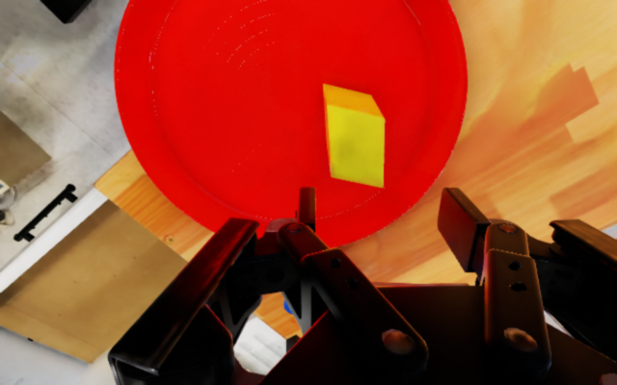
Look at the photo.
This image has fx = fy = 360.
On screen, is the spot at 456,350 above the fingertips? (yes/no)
No
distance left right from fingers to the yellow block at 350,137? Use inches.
0.5 inches to the left
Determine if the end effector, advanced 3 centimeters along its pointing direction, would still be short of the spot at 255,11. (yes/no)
Yes
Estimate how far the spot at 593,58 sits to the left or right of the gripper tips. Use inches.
4.8 inches to the right
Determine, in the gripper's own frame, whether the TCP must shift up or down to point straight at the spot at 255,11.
Up
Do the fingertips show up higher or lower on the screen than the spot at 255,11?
Lower
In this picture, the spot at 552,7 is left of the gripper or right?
Right
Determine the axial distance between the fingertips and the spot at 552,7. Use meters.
Approx. 0.052 meters
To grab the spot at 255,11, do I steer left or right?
Left
